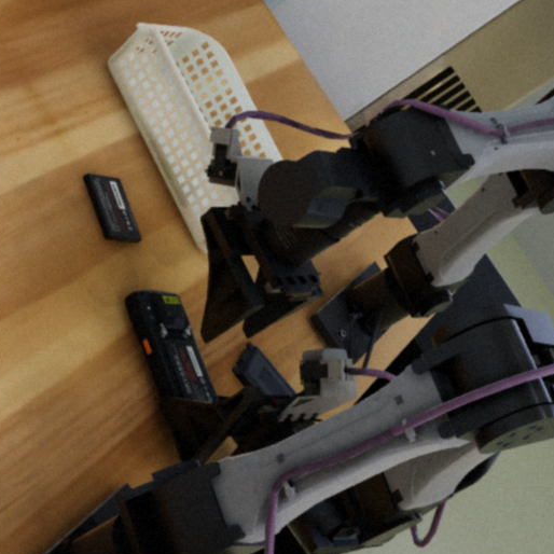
Need the farther of point (304, 379) and the white plastic basket seen at (170, 126) from the camera. The white plastic basket seen at (170, 126)
For my depth test, please say which of point (153, 357) and point (403, 324) is the farther object. Point (403, 324)
Camera-to-point (469, 433) range (meters)? Around 1.04 meters
Based on this photo, what's the distance between the white plastic basket seen at (170, 126) and point (469, 433) (meters)? Around 0.65 meters
Camera-to-point (405, 501) range (meters)? Around 1.22 meters
